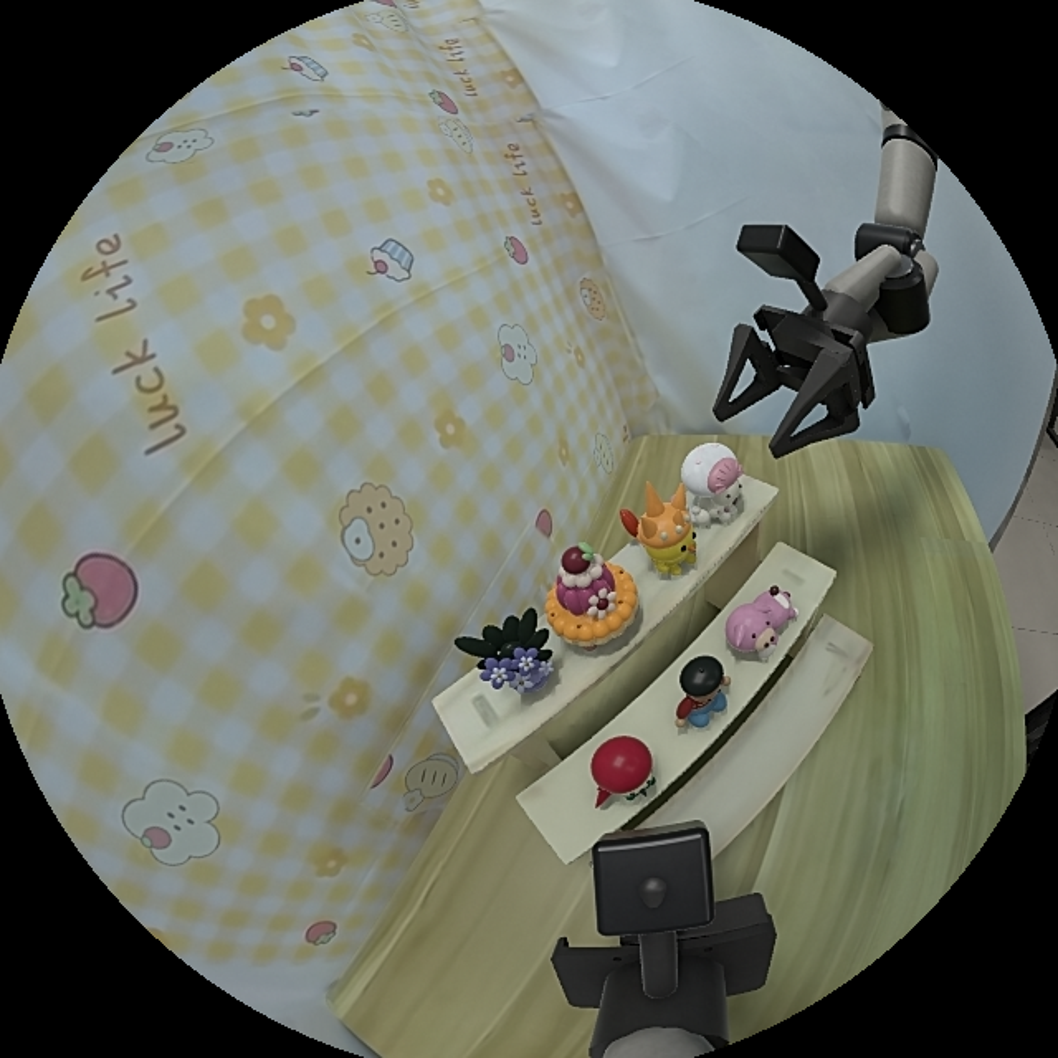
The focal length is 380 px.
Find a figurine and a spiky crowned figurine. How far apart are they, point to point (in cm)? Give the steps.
Figurine: at (605, 595), depth ≈ 20.4 cm
Spiky crowned figurine: at (678, 534), depth ≈ 21.9 cm
Offset across the image ≈ 5.9 cm
Depth offset = 21.9 - 20.4 = 1.5 cm
Straight-line distance = sqrt(offset across the image^2 + depth offset^2) = sqrt(5.9^2 + 1.5^2) = 6.1 cm
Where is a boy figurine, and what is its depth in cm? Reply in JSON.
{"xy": [700, 671], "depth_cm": 18.9}
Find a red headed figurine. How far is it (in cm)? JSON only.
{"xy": [619, 754], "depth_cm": 17.5}
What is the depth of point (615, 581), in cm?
22.2
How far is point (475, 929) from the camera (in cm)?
20.8
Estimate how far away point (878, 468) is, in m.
0.401
